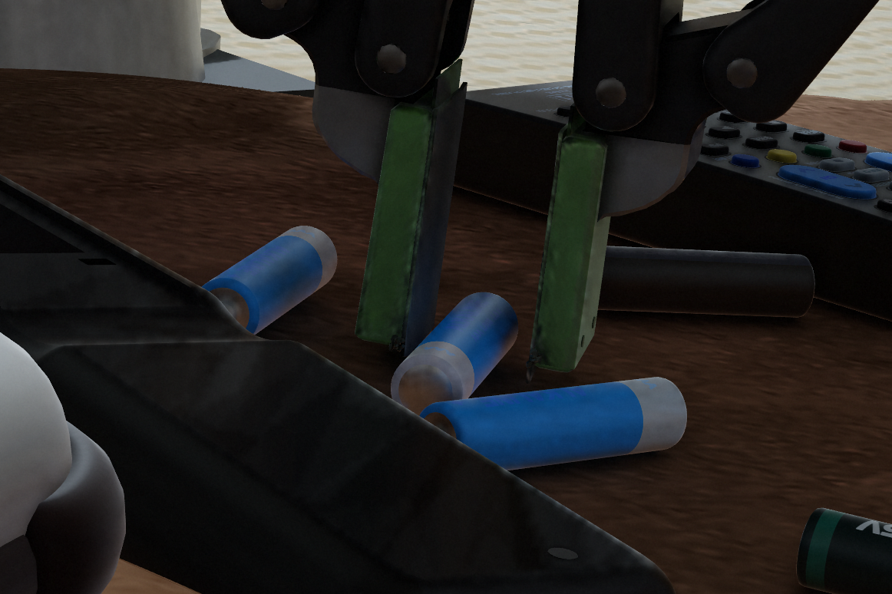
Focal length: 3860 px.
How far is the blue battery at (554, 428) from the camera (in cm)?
52.2
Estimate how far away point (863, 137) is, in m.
0.798
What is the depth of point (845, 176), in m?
0.658
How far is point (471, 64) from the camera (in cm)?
123.0
